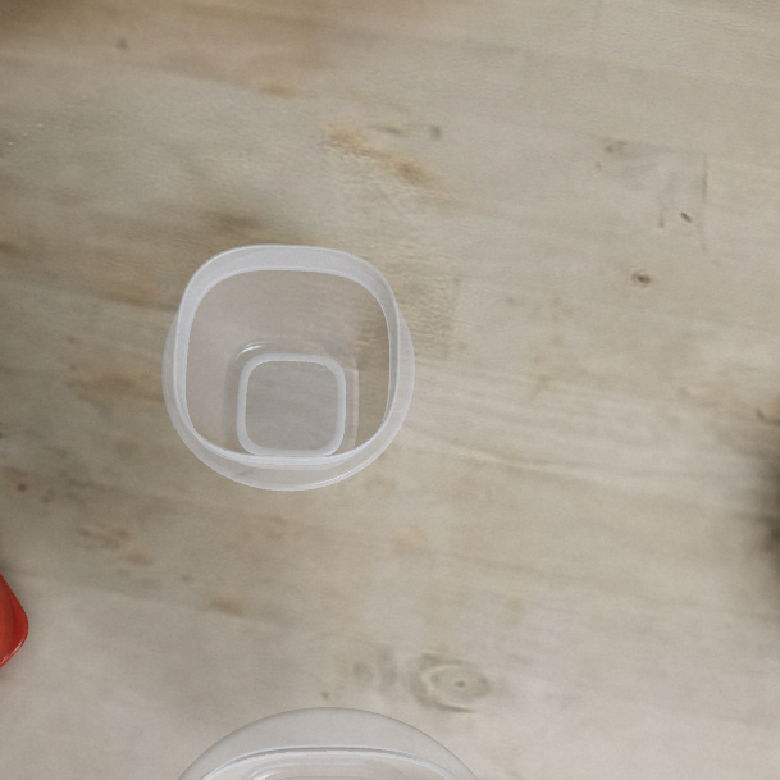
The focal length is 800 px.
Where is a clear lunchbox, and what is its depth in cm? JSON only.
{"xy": [295, 383], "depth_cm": 28.3}
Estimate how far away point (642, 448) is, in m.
0.280
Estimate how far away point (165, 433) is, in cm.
28.0
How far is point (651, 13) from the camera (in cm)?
32.5
